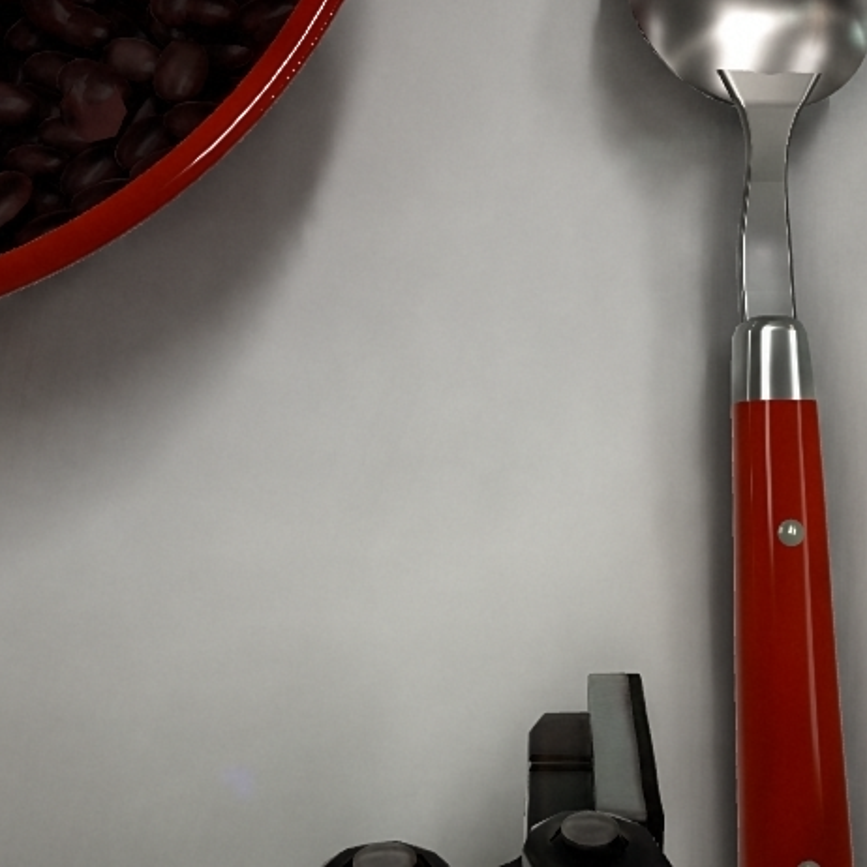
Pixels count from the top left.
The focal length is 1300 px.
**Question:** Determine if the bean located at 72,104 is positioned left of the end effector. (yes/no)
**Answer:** Yes.

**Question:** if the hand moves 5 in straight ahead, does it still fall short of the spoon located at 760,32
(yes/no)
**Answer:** No.

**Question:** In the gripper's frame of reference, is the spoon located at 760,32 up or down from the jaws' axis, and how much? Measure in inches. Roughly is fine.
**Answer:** Up 4 in.

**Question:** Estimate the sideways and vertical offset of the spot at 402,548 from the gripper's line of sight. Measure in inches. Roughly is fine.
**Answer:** Left 2 in; up 0 in.

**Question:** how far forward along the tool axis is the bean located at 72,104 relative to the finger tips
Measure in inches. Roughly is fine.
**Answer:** Roughly 2 in.

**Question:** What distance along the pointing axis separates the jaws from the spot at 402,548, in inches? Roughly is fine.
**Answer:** Roughly 2 in.

